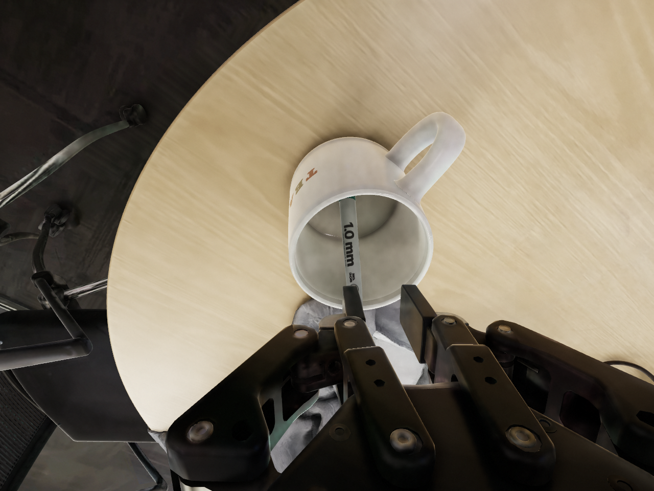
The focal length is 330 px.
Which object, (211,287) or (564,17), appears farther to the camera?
(211,287)

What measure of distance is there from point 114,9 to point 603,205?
1106mm

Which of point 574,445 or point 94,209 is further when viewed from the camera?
point 94,209

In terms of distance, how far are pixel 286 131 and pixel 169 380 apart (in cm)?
33.9

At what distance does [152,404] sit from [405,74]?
48.0 cm

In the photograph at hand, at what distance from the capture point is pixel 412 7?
0.222 meters

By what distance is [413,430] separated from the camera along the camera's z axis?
0.233ft

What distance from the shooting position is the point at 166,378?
40.6 centimetres

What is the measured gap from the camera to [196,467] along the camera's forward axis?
7.2 centimetres

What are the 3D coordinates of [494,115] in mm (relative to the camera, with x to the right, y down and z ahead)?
(132, -102, 259)

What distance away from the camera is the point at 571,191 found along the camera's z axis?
0.962 ft

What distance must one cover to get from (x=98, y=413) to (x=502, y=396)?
42.90 inches

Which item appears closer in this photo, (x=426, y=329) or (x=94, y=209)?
(x=426, y=329)

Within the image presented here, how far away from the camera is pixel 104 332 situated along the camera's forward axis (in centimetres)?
69.8

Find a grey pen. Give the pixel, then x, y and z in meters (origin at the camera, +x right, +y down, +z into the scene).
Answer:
(355, 279), at (0.019, 0.022, 0.216)

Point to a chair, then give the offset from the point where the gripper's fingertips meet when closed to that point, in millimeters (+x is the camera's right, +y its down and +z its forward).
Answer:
[138, 115], offset (-552, -391, 746)

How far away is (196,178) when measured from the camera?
0.278 m

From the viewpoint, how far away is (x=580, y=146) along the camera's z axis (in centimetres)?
27.3

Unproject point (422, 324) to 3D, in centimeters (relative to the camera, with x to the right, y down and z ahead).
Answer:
(3.9, 3.2, 13.5)
